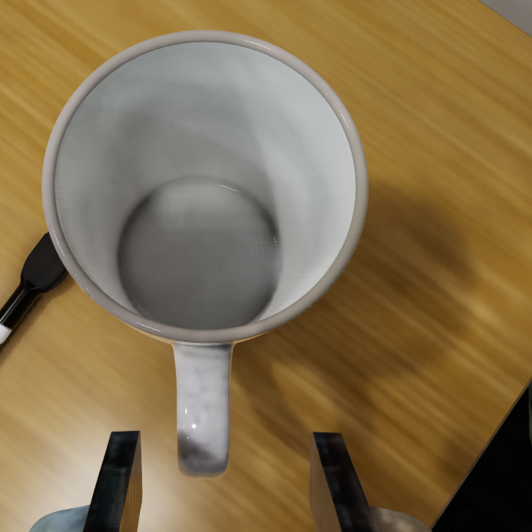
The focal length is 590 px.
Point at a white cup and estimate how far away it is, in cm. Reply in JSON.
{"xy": [210, 239], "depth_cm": 27.3}
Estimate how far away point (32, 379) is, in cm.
26.8
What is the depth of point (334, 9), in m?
0.303
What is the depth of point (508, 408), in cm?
26.9
